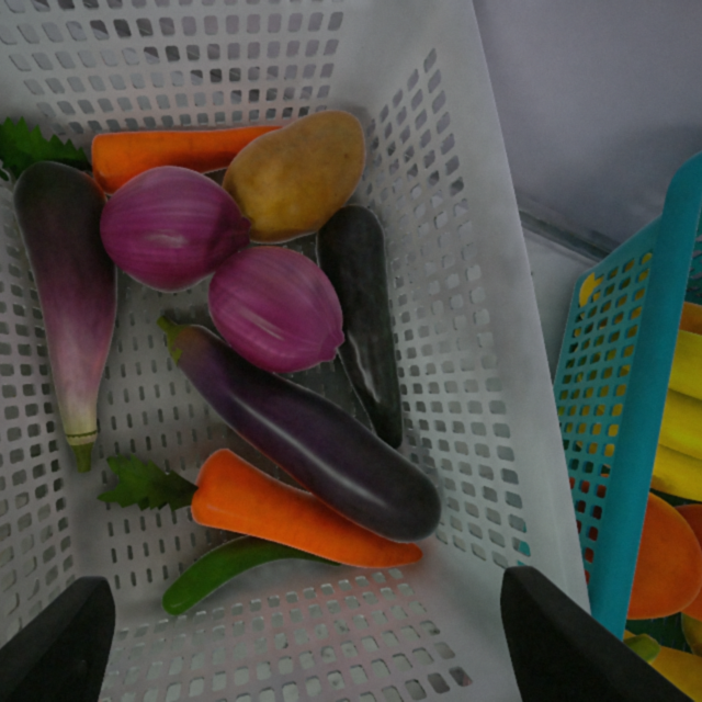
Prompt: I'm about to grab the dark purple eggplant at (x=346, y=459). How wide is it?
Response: ~0.045m

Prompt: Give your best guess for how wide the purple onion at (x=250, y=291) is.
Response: ~0.065m

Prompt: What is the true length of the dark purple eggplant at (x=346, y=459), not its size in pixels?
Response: ~0.191m

